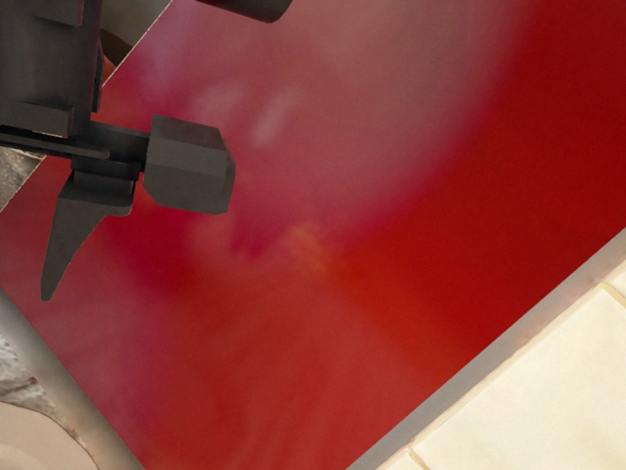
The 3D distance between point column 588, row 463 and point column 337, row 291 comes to 210 mm.
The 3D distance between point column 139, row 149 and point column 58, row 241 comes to 54 mm.
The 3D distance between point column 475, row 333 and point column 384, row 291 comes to 71 mm.
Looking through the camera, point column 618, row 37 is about 321 mm away.
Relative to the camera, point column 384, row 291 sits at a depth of 354 mm.
